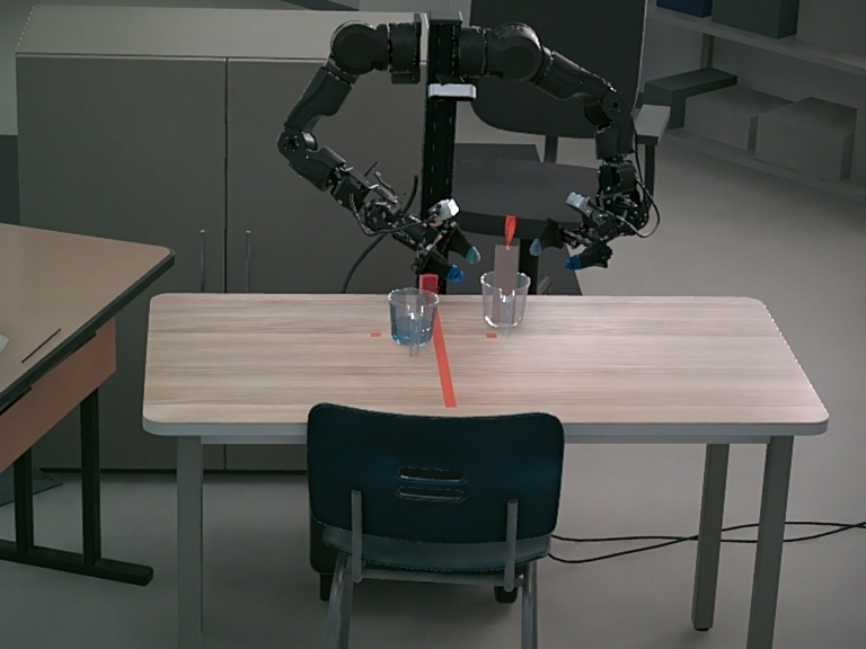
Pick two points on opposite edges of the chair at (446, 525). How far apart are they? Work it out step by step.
Real size ~ 40.9 cm
Edge pixels: (325, 525), (555, 525)
Size in the image = 555 - 325 = 230 px
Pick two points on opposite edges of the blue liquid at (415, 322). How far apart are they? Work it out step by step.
Real size ~ 8.2 cm
Edge pixels: (390, 318), (433, 326)
Size in the image = sqrt((433 - 390)**2 + (326 - 318)**2) = 44 px
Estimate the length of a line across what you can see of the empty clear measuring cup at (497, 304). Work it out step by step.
Real size ~ 8.1 cm
Edge pixels: (482, 304), (525, 306)
Size in the image = sqrt((525 - 482)**2 + (306 - 304)**2) = 43 px
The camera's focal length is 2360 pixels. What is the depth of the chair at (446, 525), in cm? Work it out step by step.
Depth = focal length * real size / size in the image = 2360 * 40.9 / 230 = 419.7 cm
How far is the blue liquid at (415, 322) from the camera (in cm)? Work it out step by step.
Depth = focal length * real size / size in the image = 2360 * 8.2 / 44 = 439.8 cm
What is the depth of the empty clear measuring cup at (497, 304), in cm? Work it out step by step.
Depth = focal length * real size / size in the image = 2360 * 8.1 / 43 = 444.6 cm
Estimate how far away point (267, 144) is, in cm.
513.3
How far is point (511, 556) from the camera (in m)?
4.166
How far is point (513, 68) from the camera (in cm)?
451.8
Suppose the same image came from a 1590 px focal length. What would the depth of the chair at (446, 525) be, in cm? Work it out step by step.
Depth = focal length * real size / size in the image = 1590 * 40.9 / 230 = 282.7 cm
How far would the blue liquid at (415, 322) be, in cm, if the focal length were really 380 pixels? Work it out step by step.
Depth = focal length * real size / size in the image = 380 * 8.2 / 44 = 70.8 cm
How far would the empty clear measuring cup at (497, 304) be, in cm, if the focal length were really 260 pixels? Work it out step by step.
Depth = focal length * real size / size in the image = 260 * 8.1 / 43 = 49.0 cm
